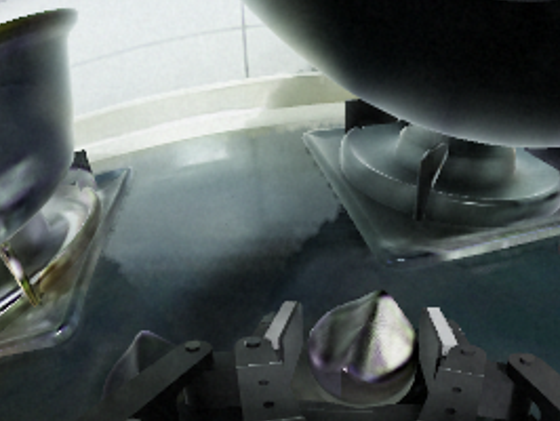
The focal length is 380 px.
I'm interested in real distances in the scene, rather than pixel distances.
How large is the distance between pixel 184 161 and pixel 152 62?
0.205m

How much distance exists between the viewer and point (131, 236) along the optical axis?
10.54 inches

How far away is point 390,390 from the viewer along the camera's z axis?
12.5cm

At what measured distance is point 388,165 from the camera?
0.308 metres

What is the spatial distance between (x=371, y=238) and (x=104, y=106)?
0.451m

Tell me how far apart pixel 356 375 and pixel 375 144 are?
26.6 cm

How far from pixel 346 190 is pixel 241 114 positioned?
0.953 feet

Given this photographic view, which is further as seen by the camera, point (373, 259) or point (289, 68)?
point (289, 68)

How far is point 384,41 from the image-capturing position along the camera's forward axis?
0.493ft

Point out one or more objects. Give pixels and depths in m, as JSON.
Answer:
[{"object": "cooking pot", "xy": [1, 108], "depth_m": 0.165}, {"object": "black wok", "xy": [464, 57], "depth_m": 0.134}, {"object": "hob knob", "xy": [375, 350], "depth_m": 0.132}]

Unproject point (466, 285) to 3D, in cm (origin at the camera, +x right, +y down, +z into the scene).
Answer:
(10.2, 3.9, 18.7)

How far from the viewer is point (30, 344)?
179 mm

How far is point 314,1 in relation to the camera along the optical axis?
15.1 cm

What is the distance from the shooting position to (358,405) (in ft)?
0.423

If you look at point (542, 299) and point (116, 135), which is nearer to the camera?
point (542, 299)

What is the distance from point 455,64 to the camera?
5.54 inches

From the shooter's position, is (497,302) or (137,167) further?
(137,167)

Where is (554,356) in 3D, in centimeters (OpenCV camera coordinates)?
(12.9, 6.6, 13.6)
